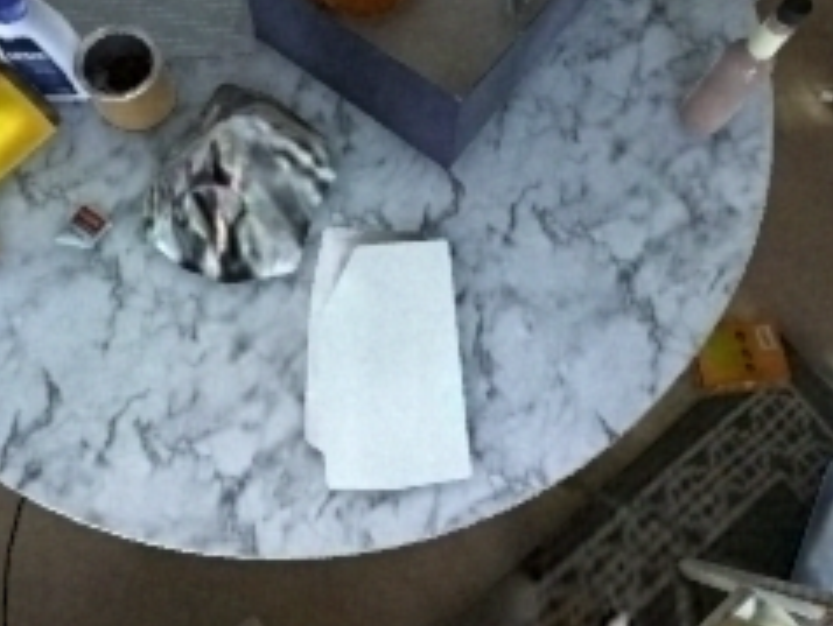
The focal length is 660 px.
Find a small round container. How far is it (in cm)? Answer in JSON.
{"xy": [127, 106], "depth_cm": 65.1}
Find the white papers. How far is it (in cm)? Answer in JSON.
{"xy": [369, 333], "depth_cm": 63.6}
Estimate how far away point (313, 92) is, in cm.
71.3
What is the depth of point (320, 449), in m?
0.614
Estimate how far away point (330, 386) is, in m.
0.625
